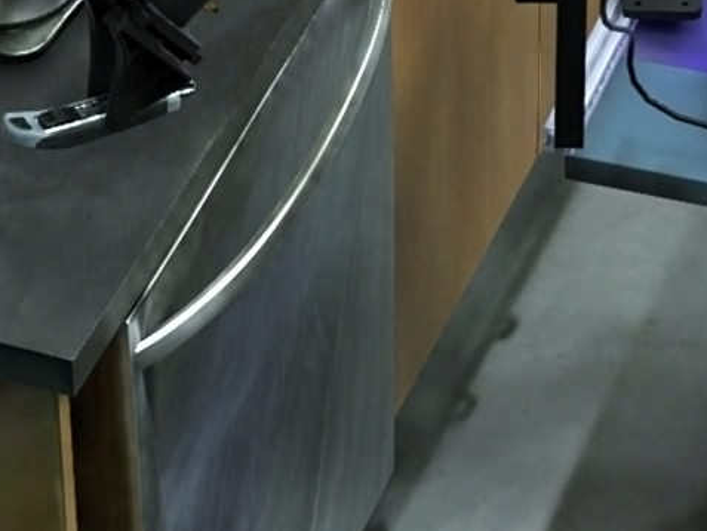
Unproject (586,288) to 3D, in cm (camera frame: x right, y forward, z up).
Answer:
(23.8, 571.8, -2.3)

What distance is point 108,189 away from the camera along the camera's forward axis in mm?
4533

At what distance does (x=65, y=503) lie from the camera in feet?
14.836

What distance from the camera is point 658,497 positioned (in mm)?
5492

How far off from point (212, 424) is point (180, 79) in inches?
15.54

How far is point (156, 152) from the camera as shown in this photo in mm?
4566

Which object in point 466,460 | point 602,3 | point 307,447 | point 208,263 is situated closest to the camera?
point 602,3

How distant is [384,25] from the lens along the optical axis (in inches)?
189.59

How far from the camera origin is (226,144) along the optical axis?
461.1cm

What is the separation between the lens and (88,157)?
4.562m

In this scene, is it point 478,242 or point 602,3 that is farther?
point 478,242

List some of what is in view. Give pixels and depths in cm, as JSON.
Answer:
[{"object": "dishwasher door", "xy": [282, 287], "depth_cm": 484.0}]

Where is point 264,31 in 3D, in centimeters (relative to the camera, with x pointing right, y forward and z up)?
(-7.4, 467.8, 19.5)

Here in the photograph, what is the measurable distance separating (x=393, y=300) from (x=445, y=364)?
446 mm

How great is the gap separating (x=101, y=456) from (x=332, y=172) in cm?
43.9

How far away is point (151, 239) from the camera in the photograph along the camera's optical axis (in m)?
4.492

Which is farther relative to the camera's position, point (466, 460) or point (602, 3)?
point (466, 460)

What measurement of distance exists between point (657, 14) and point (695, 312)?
3.148 ft
